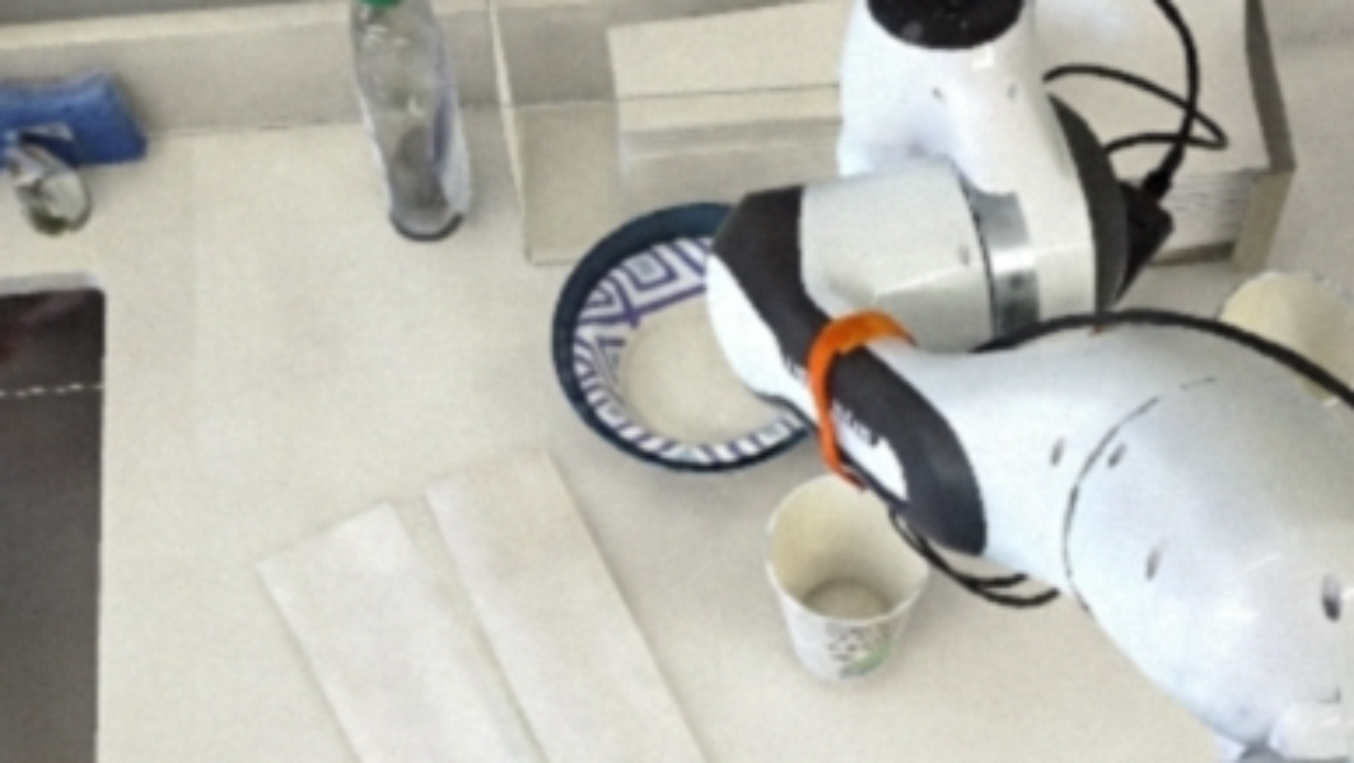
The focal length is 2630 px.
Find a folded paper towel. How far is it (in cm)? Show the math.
Pixel: (467, 600)
Edges: (351, 741), (622, 603)
Apparent size = sqrt((622 - 351)^2 + (741 - 603)^2) = 304 px
True size ≈ 16.9 cm
Distance = focal length * true size / apparent size = 2630 * 16.9 / 304 = 146.2 cm
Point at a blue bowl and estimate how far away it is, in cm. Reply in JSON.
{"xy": [607, 257], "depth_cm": 152.8}
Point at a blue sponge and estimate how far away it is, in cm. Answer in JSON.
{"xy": [33, 113], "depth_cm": 156.5}
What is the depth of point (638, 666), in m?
1.476
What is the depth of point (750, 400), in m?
1.533
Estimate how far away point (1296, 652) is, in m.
0.843
